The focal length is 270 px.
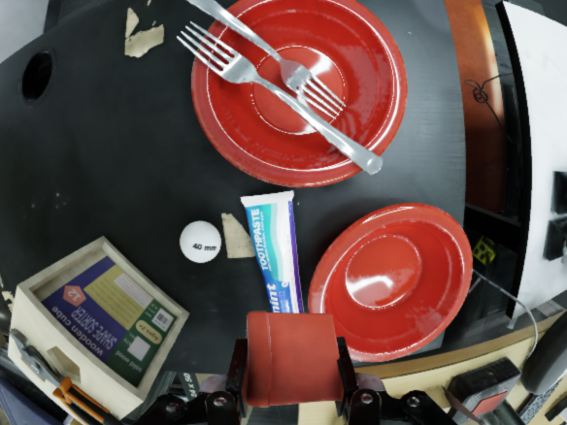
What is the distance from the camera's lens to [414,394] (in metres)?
0.083

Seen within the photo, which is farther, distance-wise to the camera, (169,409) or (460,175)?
(460,175)

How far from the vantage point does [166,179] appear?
0.258 meters

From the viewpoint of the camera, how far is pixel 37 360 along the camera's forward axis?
0.142 metres

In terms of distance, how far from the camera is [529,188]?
1.166 ft

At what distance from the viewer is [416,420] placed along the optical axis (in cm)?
7.1

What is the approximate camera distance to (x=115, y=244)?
27.4cm

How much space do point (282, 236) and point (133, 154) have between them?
0.176 metres

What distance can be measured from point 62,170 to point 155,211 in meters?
0.144

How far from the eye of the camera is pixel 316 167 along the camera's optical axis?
0.682 ft

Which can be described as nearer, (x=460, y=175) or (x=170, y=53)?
(x=170, y=53)

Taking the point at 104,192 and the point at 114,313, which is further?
the point at 104,192

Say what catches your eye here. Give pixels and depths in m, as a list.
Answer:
- toothpaste tube [263, 229]: 0.249 m
- red cylinder [290, 347]: 0.116 m
- round dark case [543, 375]: 0.253 m
- red bowl [415, 273]: 0.282 m
- wooden shape sorter cube [83, 320]: 0.180 m
- fork [237, 65]: 0.191 m

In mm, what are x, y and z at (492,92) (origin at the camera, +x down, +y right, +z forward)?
(-546, 954, 897)

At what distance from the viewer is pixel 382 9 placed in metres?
0.217

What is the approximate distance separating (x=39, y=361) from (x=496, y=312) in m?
1.802

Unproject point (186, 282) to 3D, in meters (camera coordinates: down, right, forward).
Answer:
(0.079, -0.108, 0.284)

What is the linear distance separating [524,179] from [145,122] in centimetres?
60.6
